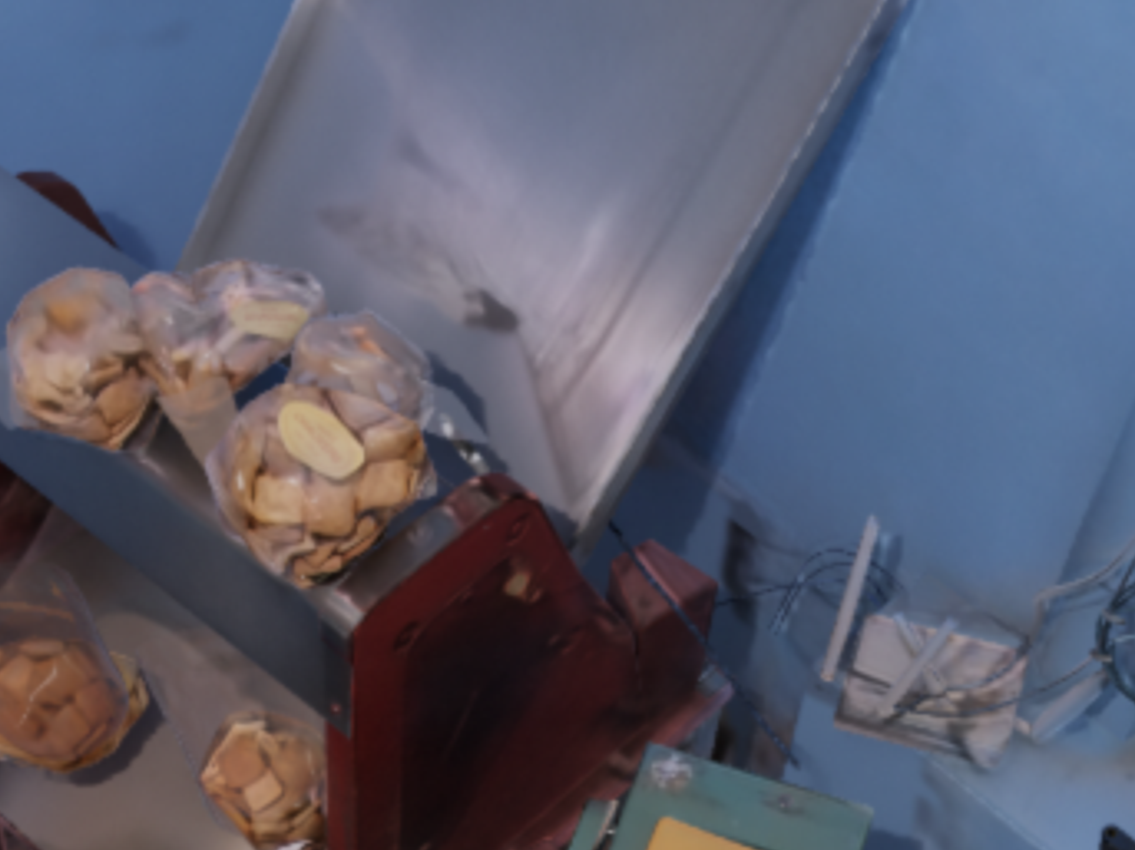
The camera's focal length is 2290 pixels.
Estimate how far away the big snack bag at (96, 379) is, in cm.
160.5
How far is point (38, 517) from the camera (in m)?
2.08
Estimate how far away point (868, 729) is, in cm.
194.5
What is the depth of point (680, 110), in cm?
175.6
